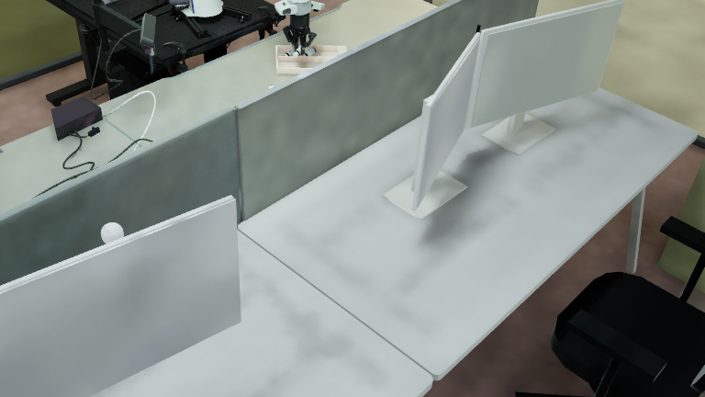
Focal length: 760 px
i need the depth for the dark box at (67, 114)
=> 2.60 metres.
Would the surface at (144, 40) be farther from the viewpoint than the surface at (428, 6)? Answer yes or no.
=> No.
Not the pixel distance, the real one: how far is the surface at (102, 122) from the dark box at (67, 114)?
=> 0.12 metres.
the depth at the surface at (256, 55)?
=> 3.08 metres.
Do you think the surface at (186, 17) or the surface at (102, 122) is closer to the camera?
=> The surface at (102, 122).
